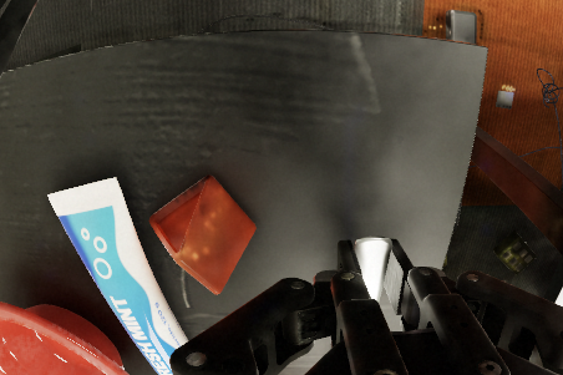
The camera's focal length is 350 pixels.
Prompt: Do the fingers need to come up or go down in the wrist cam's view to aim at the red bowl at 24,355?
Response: down

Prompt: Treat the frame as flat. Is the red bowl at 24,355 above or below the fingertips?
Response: below

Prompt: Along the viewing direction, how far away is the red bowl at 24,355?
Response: around 222mm

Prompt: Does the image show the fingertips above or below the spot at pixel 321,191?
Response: below

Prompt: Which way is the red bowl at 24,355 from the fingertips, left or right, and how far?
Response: left: 290mm

